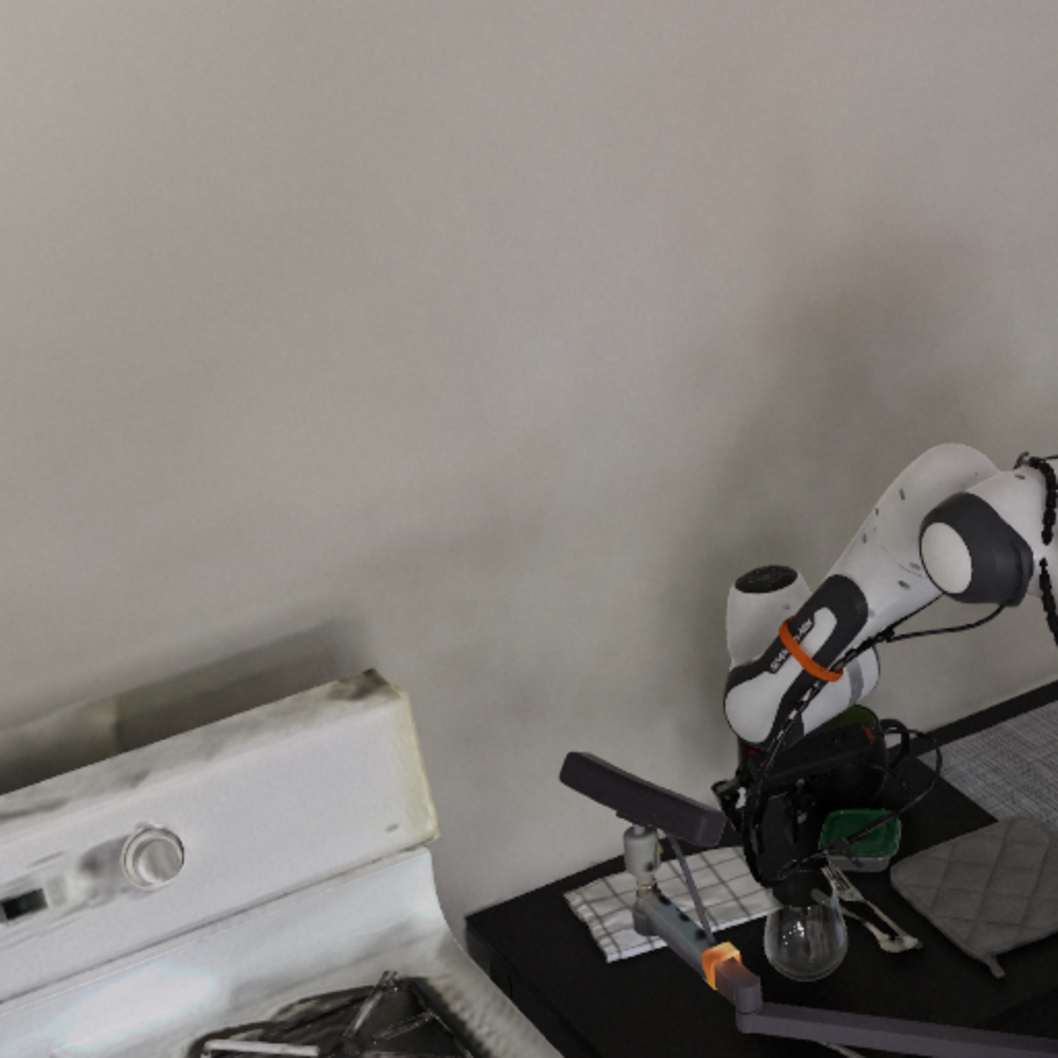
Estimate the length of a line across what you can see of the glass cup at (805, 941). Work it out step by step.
Real span ≈ 11.9 cm
Edges: (805, 870), (805, 981)
Span in pixels = 981 − 870 = 111 px
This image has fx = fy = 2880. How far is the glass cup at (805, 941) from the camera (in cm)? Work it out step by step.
Depth = focal length × real span / span in pixels = 2880 × 11.9 / 111 = 308.8 cm
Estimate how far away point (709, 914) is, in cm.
321.5
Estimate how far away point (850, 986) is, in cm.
309.6
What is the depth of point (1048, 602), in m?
2.63
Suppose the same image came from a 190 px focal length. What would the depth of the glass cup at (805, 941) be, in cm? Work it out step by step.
Depth = focal length × real span / span in pixels = 190 × 11.9 / 111 = 20.4 cm
